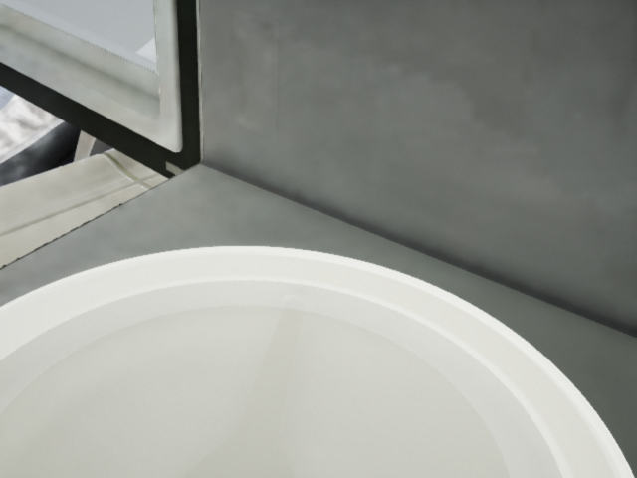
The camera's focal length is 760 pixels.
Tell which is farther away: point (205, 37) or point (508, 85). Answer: point (205, 37)
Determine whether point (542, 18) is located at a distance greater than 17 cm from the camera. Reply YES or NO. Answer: YES
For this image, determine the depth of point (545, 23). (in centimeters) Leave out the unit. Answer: 31.9
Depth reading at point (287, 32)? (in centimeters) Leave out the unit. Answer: 39.6
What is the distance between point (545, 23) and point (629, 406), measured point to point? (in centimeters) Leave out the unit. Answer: 16.3
